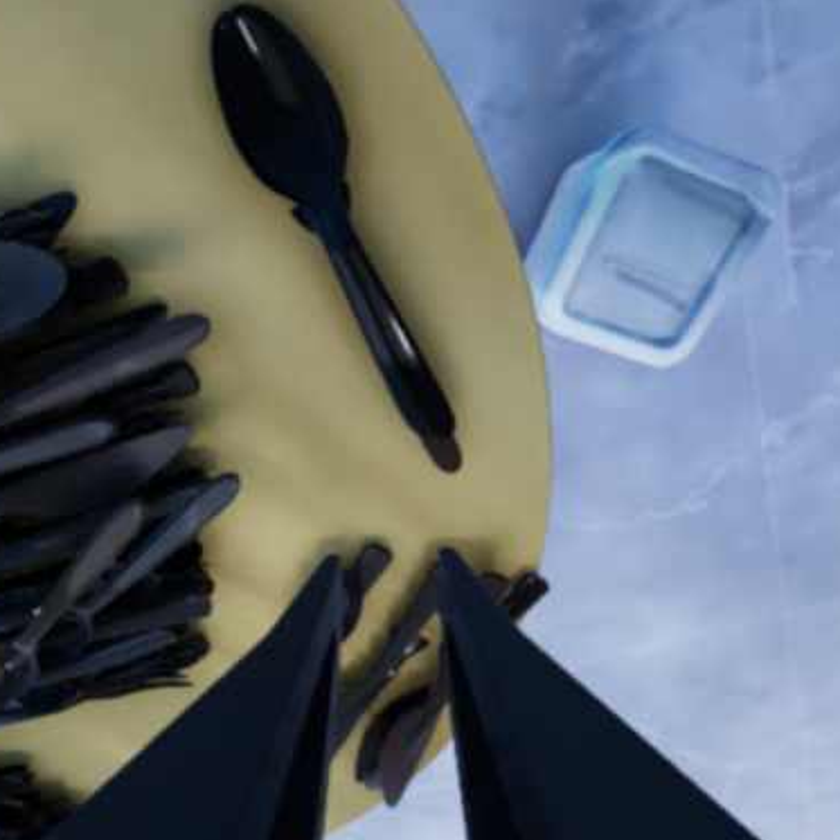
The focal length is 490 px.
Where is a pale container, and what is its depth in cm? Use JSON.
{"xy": [669, 226], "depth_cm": 59.9}
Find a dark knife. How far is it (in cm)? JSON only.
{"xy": [390, 764], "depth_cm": 24.3}
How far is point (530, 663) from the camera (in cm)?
6.4
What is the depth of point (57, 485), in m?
0.180
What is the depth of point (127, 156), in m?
0.150
